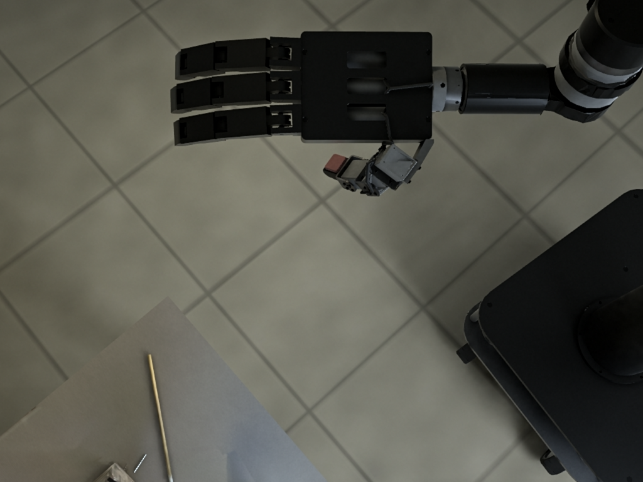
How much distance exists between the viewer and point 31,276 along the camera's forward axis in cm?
204.7

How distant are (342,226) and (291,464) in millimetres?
1048

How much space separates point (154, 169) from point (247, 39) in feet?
5.05

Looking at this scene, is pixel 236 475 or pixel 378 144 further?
pixel 378 144

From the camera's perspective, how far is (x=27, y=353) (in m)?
1.98

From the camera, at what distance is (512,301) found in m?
1.67

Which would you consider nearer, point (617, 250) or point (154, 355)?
point (154, 355)

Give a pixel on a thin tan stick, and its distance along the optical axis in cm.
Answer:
(167, 460), 117.8 cm

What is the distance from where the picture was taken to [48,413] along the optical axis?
119.9 centimetres

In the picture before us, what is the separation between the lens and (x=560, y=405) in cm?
159.6

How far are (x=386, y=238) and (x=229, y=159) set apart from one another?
0.55 m

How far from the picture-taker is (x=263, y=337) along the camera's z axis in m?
2.02

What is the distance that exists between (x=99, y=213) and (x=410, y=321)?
98.6cm

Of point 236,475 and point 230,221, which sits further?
point 230,221

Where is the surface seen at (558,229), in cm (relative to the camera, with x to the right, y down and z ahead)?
(73.5, -3.6, 217.4)

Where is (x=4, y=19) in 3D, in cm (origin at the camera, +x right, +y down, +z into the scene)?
(-104.9, -73.4, 231.9)

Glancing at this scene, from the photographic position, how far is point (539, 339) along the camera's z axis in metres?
1.64

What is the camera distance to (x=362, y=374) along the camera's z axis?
2.00 metres
